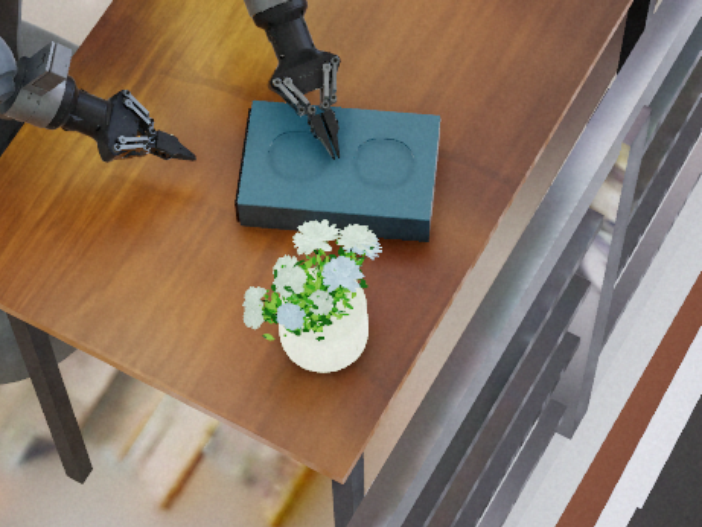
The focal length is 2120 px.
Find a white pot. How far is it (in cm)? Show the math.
Position in the image: (322, 329)
Edge pixels: (298, 363), (321, 221)
Size in pixels = sqrt((321 - 298)^2 + (363 - 221)^2) = 144 px
True size ≈ 18.0 cm
Distance = focal length * true size / size in pixels = 2120 * 18.0 / 144 = 265.0 cm
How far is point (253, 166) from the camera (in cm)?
261.3
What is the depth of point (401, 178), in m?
2.602
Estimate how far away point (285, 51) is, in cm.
258.0
